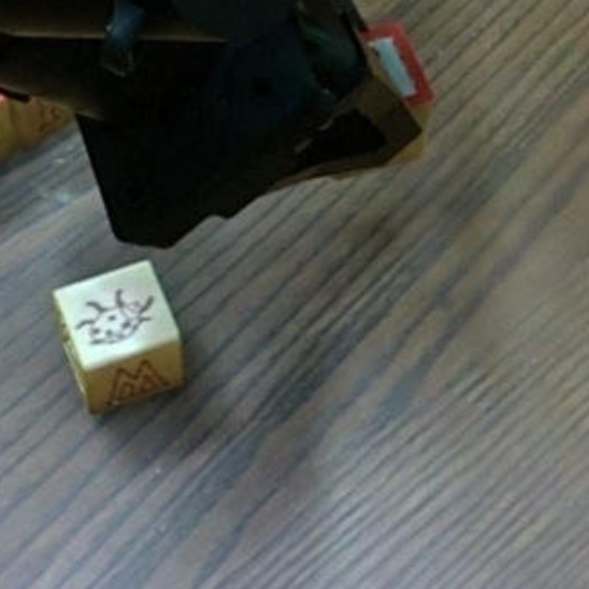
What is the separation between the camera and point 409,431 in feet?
1.83

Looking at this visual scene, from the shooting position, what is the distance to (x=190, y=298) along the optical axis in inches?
22.95

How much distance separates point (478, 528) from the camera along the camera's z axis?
1.780 feet

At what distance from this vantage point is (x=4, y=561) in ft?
1.76

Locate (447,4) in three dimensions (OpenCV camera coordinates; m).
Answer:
(0.055, -0.104, 0.648)

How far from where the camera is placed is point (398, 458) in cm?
55.4

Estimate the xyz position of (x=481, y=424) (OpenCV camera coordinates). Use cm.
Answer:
(5.7, 4.0, 56.0)

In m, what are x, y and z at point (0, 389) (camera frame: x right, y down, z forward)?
(-0.090, 0.029, 0.565)

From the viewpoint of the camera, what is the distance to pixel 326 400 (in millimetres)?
564

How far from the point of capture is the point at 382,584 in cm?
53.3

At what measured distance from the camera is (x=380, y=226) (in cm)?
59.8

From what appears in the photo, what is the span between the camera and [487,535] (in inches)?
21.32
